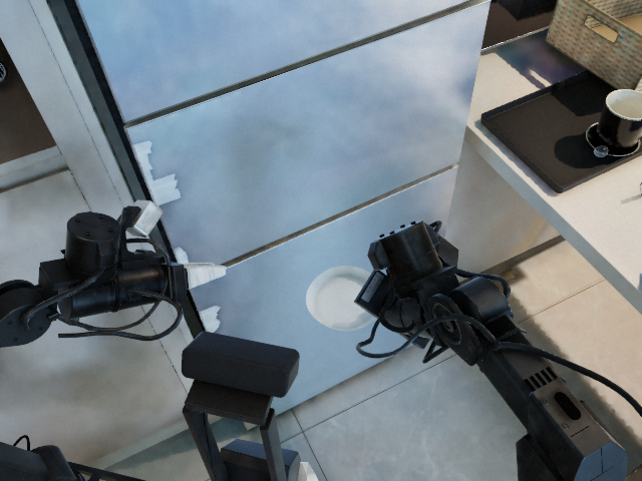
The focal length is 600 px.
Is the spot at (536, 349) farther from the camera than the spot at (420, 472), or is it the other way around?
the spot at (420, 472)
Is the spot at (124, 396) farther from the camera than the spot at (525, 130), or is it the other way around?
the spot at (124, 396)
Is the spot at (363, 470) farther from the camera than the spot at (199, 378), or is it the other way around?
the spot at (363, 470)
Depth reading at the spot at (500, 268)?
2.00 meters
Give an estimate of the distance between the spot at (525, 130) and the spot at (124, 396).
1.09 meters
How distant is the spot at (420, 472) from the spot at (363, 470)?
0.16 meters
